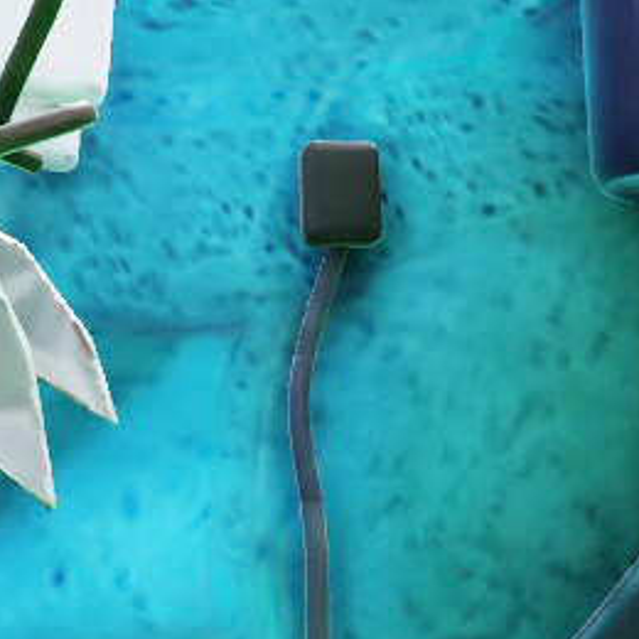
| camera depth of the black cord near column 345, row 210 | 38.0 centimetres |
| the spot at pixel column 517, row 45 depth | 41.7 centimetres |
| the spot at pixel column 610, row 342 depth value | 40.1 centimetres |
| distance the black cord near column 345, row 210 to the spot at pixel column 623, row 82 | 8.0 centimetres |
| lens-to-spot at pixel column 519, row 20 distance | 41.9 centimetres |
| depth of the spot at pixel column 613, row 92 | 36.9 centimetres |
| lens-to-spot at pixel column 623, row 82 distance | 36.5 centimetres |
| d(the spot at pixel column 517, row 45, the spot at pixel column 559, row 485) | 13.0 centimetres |
